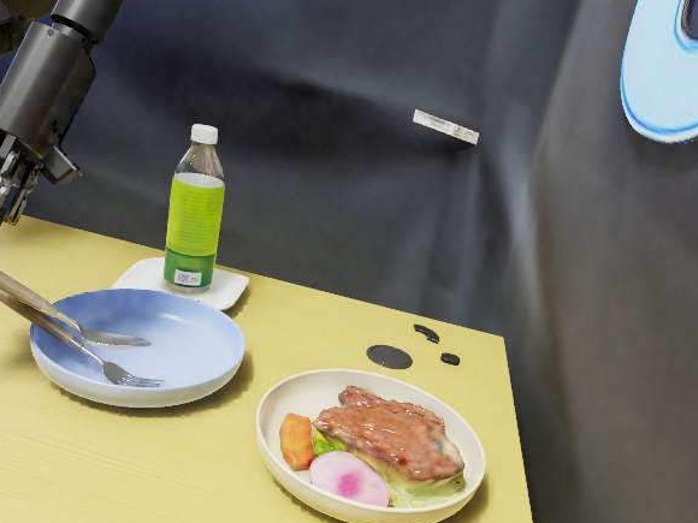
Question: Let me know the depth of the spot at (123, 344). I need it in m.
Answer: 0.598m

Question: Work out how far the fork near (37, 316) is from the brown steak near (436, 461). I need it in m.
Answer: 0.396m

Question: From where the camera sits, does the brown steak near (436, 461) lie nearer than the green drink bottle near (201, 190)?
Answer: yes

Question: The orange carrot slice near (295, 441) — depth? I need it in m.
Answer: 0.598m

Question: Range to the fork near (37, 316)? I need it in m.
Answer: 0.648m

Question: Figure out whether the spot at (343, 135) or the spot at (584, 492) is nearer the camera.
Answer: the spot at (584, 492)

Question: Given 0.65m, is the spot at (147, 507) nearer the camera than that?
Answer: yes

